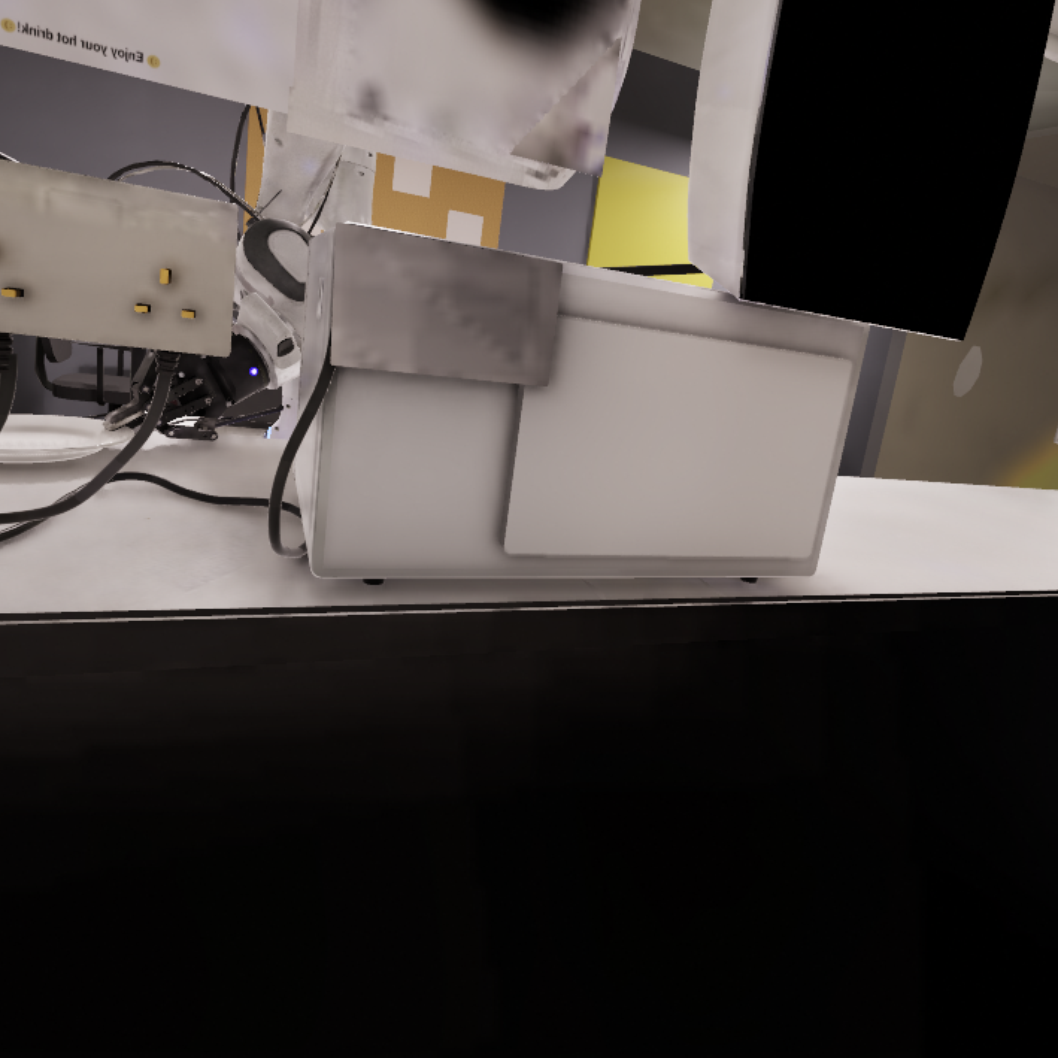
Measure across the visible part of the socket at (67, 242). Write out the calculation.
True size ~ 8.6 cm
Opposite edges: (57, 338), (76, 173)
Size in the image = sqrt((76 - 57)**2 + (338 - 173)**2) = 166 px
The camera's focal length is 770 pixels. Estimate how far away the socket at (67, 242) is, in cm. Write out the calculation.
Distance = focal length * true size / size in the image = 770 * 8.6 / 166 = 39.9 cm
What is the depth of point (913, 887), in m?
0.871
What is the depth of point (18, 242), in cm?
39.5
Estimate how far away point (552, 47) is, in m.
0.479
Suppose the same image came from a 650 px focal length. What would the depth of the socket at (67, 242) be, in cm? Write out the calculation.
Distance = focal length * true size / size in the image = 650 * 8.6 / 166 = 33.7 cm
